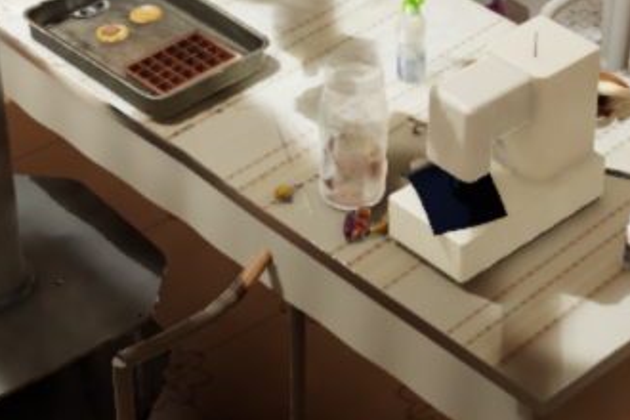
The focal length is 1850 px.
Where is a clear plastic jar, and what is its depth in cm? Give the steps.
Pixel: (352, 176)
Opposite edges: (353, 49), (353, 209)
Size in pixels = 209 - 49 = 160 px
Physical size ≈ 27.1 cm
Depth = focal length · physical size / size in pixels = 1850 · 27.1 / 160 = 313.3 cm
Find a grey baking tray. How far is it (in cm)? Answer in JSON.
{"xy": [79, 16], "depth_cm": 359.7}
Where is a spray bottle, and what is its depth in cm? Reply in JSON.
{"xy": [417, 35], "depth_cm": 335.9}
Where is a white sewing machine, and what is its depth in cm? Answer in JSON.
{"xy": [539, 128], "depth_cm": 296.4}
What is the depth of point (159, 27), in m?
3.565
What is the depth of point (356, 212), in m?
3.075
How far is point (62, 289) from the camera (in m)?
3.504
